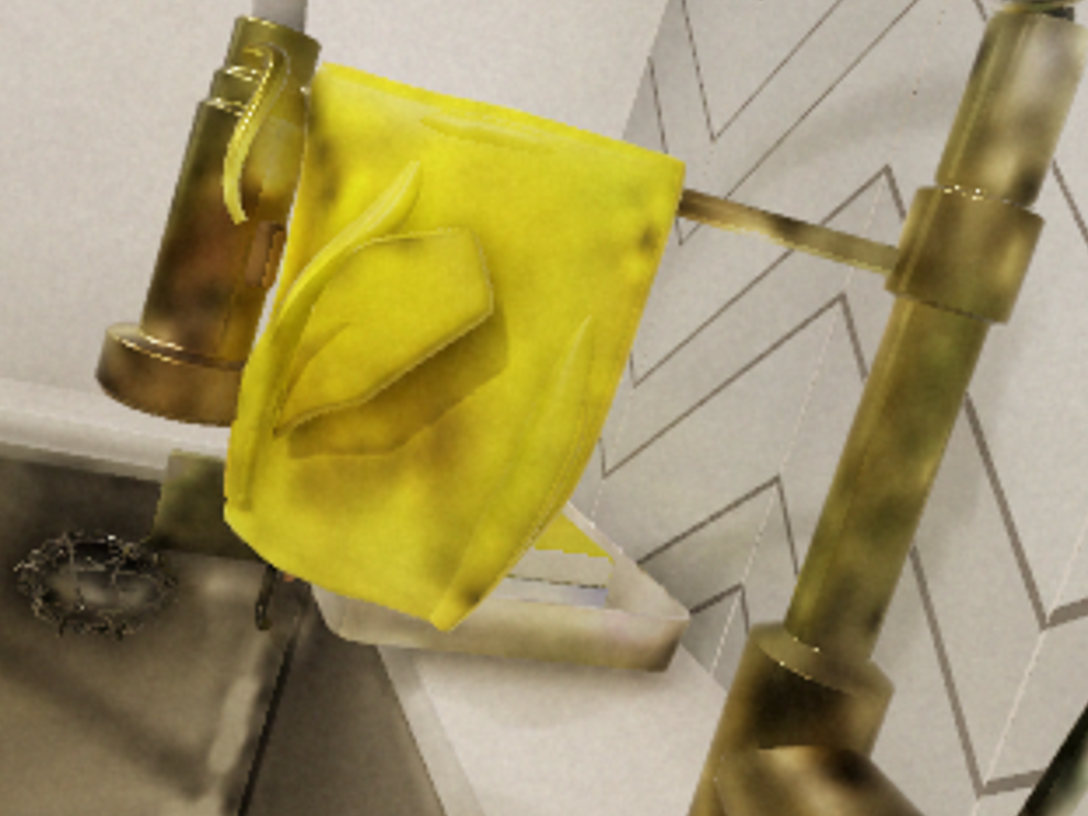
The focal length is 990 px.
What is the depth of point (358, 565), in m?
0.292
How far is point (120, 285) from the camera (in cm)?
58.7
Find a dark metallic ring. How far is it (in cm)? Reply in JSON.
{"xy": [92, 572], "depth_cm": 50.4}
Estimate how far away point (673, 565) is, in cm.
51.4
